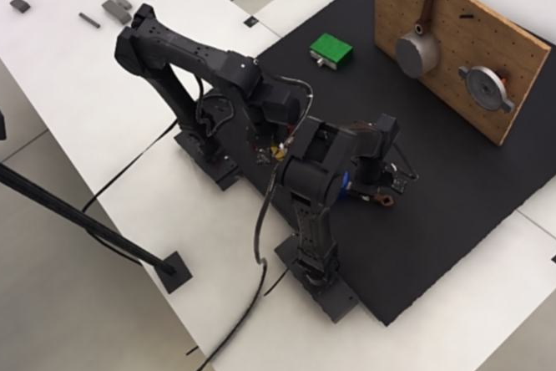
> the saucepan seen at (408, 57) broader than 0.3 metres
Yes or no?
no
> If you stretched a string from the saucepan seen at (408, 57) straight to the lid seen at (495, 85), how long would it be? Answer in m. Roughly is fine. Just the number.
0.29
